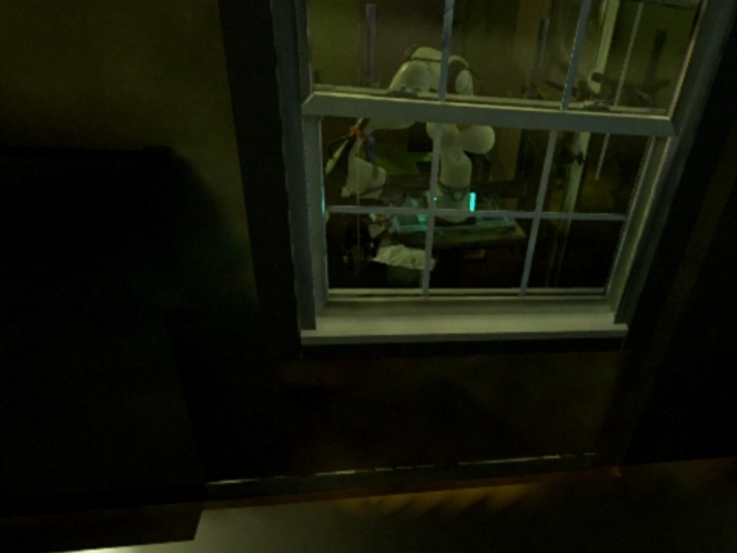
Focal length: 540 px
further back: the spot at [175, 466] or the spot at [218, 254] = the spot at [175, 466]
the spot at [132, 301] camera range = 1.57 m
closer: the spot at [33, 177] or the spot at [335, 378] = the spot at [33, 177]
